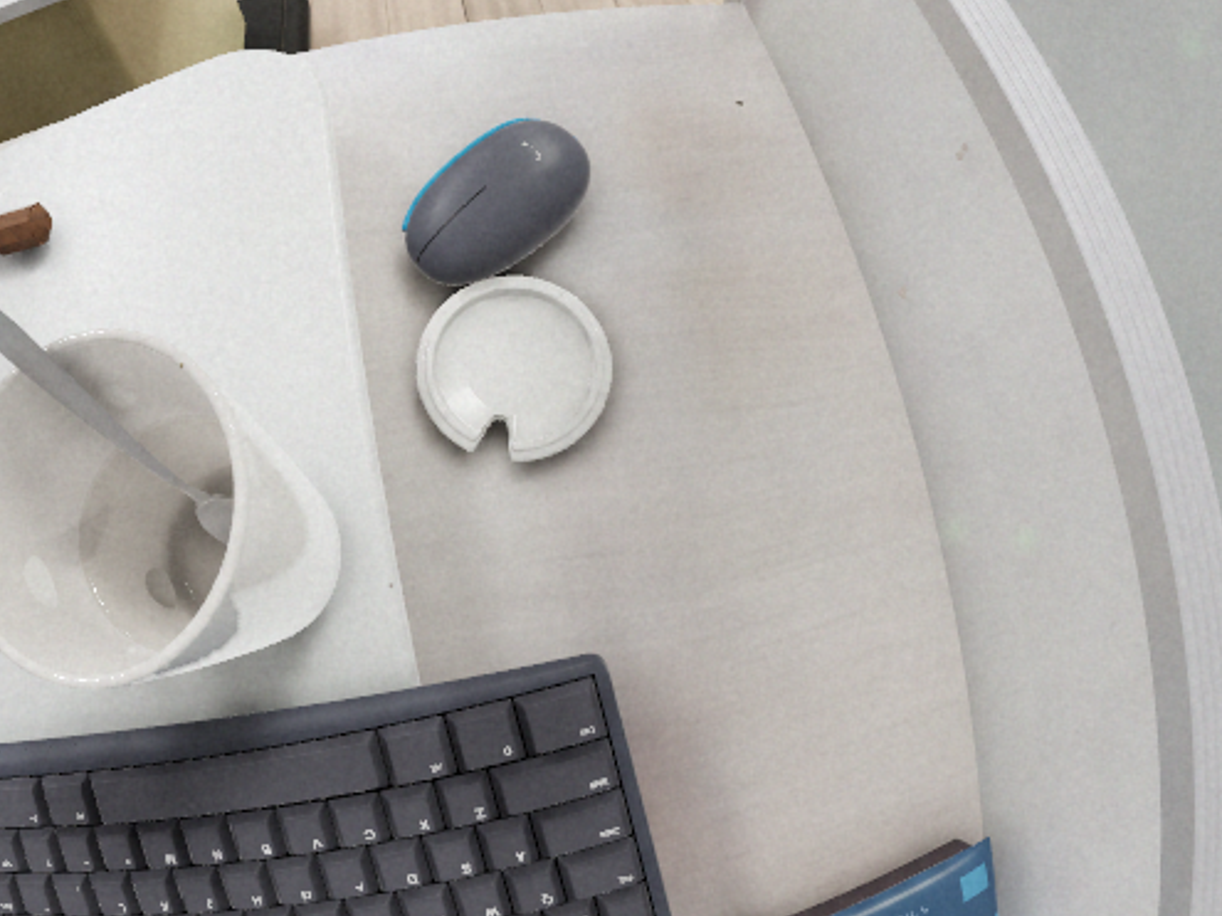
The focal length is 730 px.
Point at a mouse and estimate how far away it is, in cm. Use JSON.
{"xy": [502, 203], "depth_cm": 32.7}
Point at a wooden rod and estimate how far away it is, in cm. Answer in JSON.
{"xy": [1, 238], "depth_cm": 28.0}
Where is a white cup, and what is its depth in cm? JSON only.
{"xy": [33, 556], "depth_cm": 16.9}
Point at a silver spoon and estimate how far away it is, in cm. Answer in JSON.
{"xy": [13, 337], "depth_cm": 14.0}
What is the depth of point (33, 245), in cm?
28.8
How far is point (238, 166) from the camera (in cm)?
30.8
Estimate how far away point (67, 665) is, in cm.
14.1
